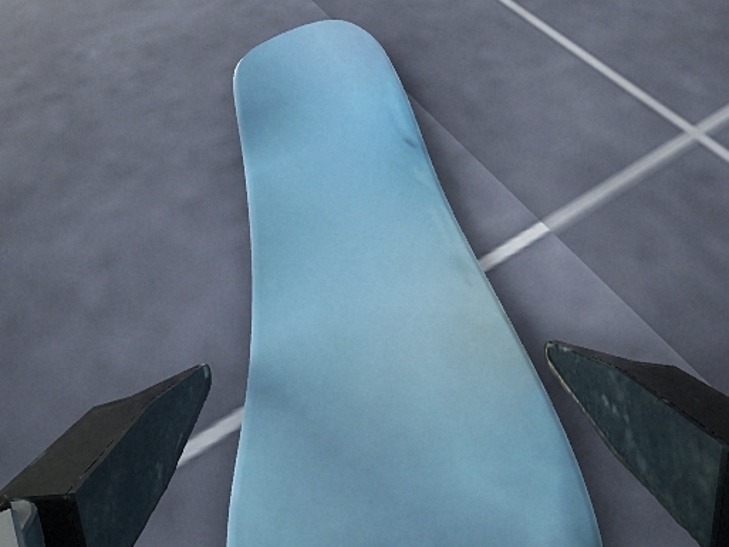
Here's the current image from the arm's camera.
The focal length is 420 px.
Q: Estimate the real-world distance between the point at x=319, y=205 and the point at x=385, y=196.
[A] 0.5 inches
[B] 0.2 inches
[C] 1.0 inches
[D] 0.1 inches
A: C
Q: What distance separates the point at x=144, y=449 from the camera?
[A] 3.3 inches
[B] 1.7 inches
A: A
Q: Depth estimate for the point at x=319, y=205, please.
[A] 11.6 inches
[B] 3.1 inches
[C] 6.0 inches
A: C
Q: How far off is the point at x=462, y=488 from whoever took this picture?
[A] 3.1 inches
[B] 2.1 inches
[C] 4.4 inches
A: C
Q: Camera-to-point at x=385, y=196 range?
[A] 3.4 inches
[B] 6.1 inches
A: B
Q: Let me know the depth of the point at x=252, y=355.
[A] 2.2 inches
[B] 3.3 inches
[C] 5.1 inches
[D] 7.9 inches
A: C
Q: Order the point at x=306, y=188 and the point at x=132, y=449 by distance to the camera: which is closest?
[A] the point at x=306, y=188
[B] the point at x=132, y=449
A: B
